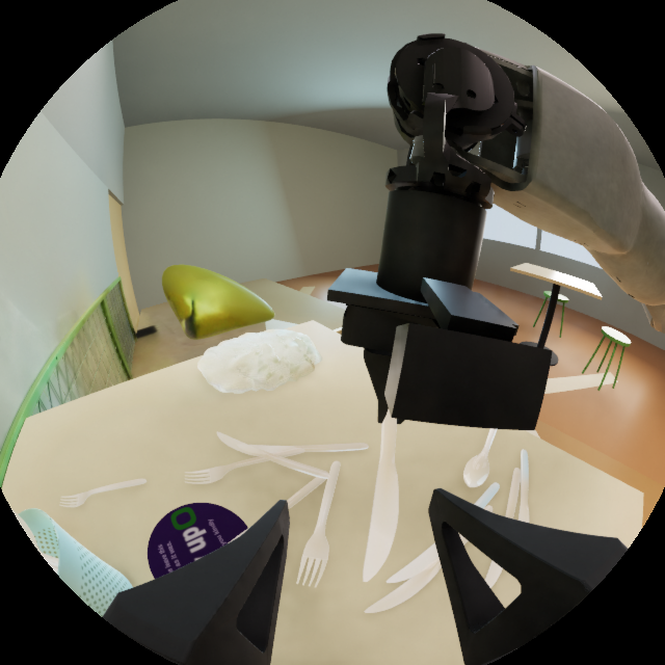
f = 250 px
Prompt: dist the white plastic bag at pixel [286, 361] to the white knife at pixel [389, 519]? Give it in meters. Answer in a sentence.
Response: It's about 0.32 m.

Prompt: Along the camera's depth axis, how much farther is the white plastic bag at pixel [286, 361] than the white knife at pixel [389, 519]? Give it in meters. Tell me briefly.
Response: 0.30 m.

Prompt: Say the depth of the spot at pixel [115, 495]. Give it in meters. Tell me briefly.
Response: Close to 0.18 m.

